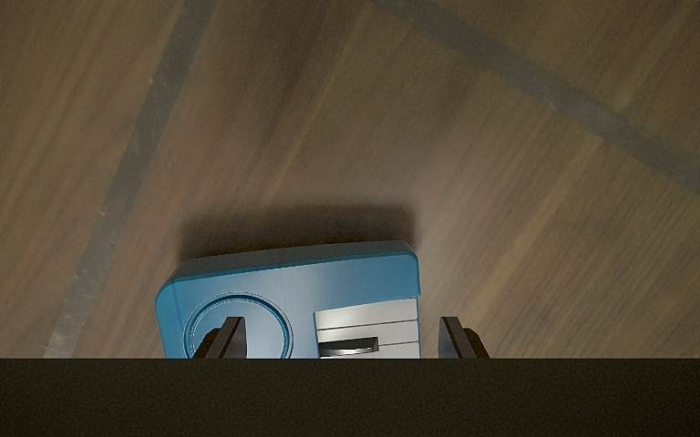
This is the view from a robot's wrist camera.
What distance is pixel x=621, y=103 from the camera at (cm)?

29.2cm

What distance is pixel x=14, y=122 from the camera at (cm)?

29.1cm

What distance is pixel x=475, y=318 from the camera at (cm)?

32.9cm

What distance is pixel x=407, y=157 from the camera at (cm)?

29.9cm

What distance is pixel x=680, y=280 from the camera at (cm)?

32.3cm

